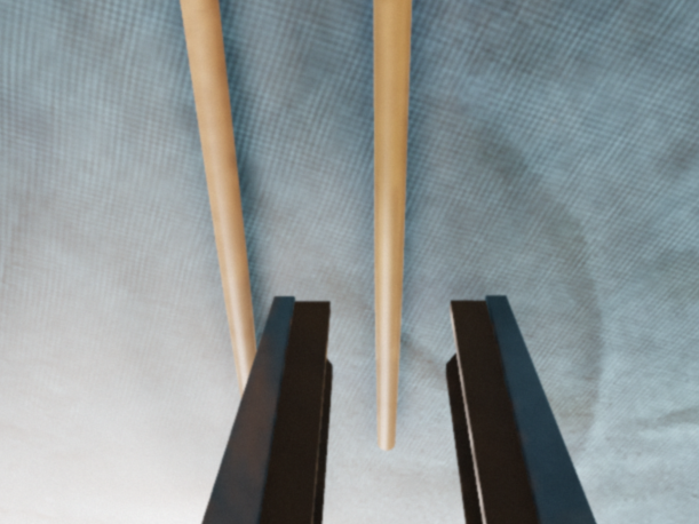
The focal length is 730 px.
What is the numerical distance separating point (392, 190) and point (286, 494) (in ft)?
0.215

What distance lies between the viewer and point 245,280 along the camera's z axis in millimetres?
170

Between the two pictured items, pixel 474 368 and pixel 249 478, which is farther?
pixel 474 368

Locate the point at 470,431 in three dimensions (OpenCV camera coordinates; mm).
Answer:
(20, 29, 124)

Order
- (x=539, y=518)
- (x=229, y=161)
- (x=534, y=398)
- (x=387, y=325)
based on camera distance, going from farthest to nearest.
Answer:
1. (x=387, y=325)
2. (x=229, y=161)
3. (x=534, y=398)
4. (x=539, y=518)

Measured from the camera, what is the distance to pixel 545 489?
0.111 meters

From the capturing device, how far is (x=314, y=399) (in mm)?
130

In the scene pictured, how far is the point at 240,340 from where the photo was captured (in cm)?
18.2

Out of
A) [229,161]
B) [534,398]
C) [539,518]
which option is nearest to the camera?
[539,518]

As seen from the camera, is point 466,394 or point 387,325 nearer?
point 466,394

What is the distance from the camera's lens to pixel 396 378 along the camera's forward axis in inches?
7.57

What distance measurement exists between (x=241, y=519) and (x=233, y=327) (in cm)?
7.6

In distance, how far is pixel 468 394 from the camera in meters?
0.130

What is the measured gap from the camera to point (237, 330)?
0.589ft

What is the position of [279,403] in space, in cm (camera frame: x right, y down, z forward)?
(-1.2, 2.5, 12.9)

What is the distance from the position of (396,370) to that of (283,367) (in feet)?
0.195

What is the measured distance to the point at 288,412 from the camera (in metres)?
0.127

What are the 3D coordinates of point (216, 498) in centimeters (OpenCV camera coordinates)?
(-2.0, 3.5, 11.1)

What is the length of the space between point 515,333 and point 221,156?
0.068 meters

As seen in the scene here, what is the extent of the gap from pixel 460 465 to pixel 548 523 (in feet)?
0.112

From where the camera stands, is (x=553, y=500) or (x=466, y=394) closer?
(x=553, y=500)

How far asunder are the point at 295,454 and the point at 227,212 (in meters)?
0.058

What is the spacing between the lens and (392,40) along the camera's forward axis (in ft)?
0.422
